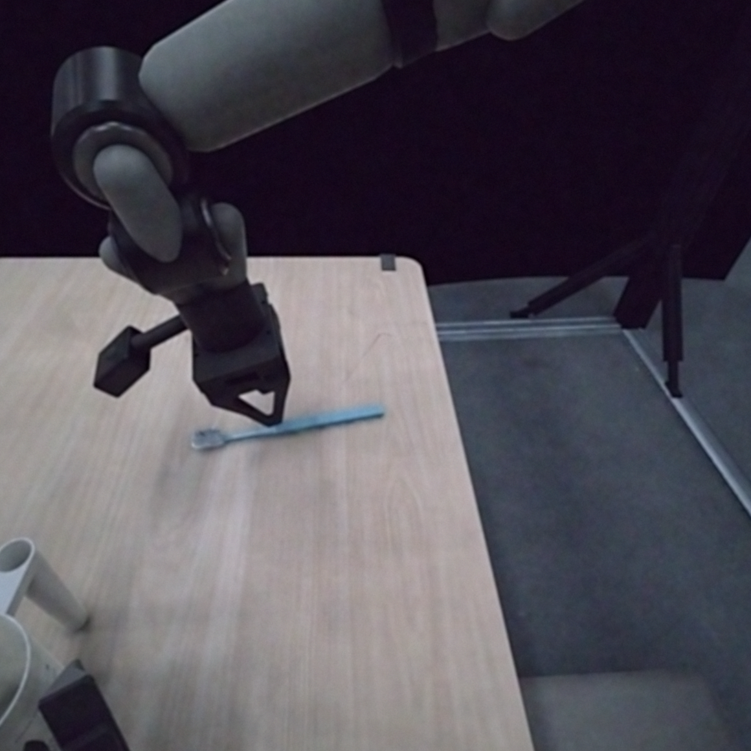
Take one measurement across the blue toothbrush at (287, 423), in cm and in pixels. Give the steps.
True span ~ 18.2 cm
Endpoints: (191, 440), (383, 408)
Apparent span = sqrt((383 - 191)**2 + (440 - 408)**2) = 195 px
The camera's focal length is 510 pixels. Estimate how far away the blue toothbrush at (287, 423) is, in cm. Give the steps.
Depth = focal length * true span / apparent span = 510 * 18.2 / 195 = 47.6 cm
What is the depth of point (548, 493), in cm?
118.7
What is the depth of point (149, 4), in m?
1.10
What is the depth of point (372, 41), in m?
0.24
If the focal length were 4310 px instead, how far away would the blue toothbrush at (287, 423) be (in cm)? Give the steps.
Depth = focal length * true span / apparent span = 4310 * 18.2 / 195 = 402.3 cm
